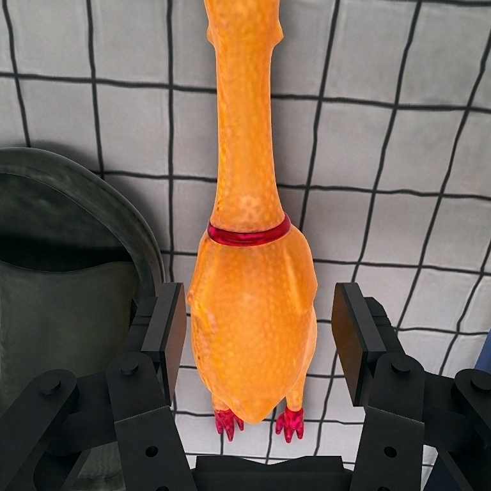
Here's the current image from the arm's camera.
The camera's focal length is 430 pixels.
<question>Point column 309, row 344 or point column 200, row 263: which one is nearer the fingertips?</question>
<answer>Point column 200, row 263</answer>
<question>Work out how far point column 254, row 101 is from the camera's viewpoint.</question>
<answer>7.3 in</answer>
<question>How far does the camera sit from the orange rubber chicken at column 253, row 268?</question>
<answer>8.3 in</answer>
<question>To point my fingers straight at point column 254, row 101, up or down in my image?</question>
<answer>Up</answer>
